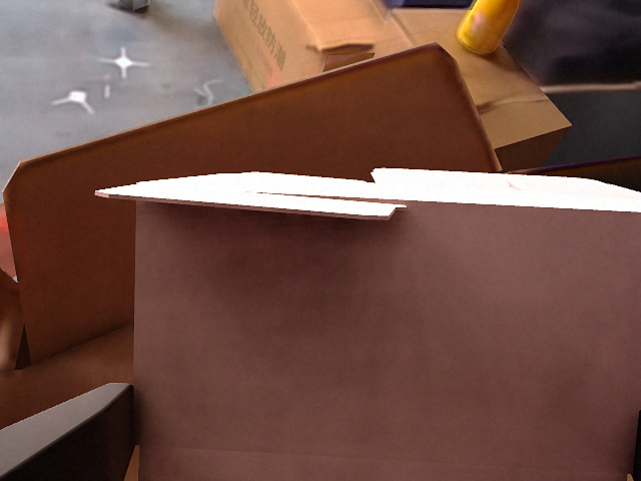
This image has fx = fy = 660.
- camera depth of the yellow cylinder located at (492, 12): 1142 mm
- distant one of point (406, 23), point (585, 350): point (406, 23)
- nearest to cam (point (85, 335)|point (316, 427)): point (316, 427)
